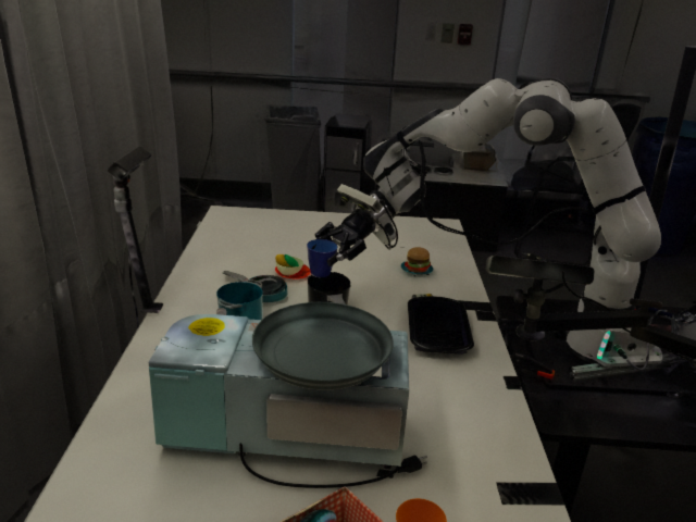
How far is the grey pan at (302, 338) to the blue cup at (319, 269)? Roughly 0.43 metres in a straight line.
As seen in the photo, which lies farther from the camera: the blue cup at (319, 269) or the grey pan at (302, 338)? I'd go with the blue cup.
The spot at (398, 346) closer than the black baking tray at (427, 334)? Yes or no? yes
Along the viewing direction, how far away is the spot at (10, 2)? Roughly 1.60 metres.
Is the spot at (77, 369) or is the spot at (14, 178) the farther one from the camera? The more distant is the spot at (77, 369).
